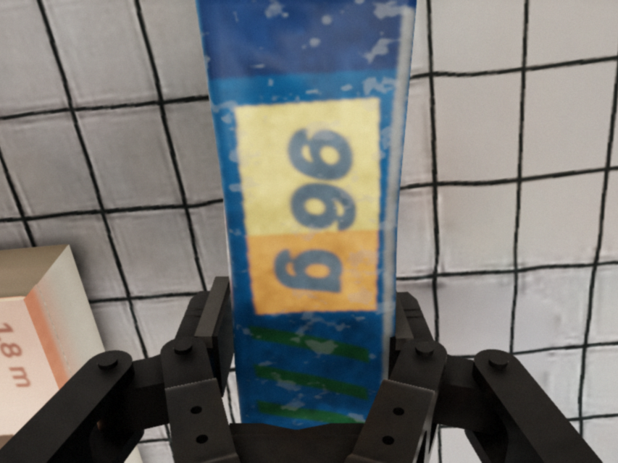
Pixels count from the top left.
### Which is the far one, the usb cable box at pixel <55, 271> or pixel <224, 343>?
usb cable box at pixel <55, 271>

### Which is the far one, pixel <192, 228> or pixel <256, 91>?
pixel <192, 228>

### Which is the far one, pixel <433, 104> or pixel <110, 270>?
pixel <110, 270>

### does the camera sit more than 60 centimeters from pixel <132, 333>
No

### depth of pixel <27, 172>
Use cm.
26.1

